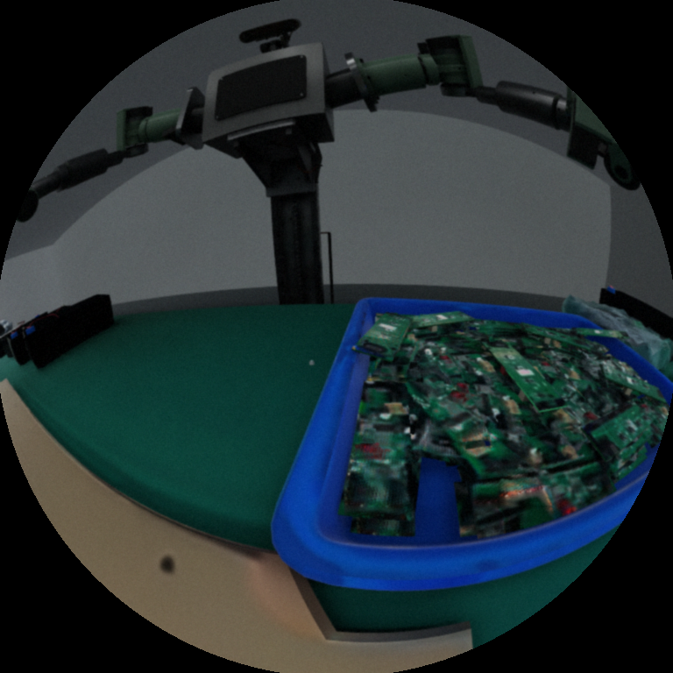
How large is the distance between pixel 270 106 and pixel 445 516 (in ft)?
1.962

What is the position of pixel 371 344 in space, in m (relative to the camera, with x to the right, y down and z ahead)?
(0.022, 0.005, 0.149)

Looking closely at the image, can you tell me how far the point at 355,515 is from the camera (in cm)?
6.4

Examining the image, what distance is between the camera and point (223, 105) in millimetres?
281

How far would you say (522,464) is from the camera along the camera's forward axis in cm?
7.2

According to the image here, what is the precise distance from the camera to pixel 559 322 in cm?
20.6

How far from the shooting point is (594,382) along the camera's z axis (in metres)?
0.109

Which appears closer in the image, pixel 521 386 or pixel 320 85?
pixel 521 386

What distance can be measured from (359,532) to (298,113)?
21.78 inches

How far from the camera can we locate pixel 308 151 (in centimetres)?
46.9

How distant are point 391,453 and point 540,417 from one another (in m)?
0.091

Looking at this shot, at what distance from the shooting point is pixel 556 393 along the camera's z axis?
93 millimetres

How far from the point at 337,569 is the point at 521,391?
131mm

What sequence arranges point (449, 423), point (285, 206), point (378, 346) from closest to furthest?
1. point (449, 423)
2. point (378, 346)
3. point (285, 206)

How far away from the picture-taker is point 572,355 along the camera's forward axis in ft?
0.484

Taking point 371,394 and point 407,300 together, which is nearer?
point 371,394

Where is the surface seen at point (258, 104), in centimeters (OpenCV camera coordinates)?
(-15.6, -46.0, 28.4)
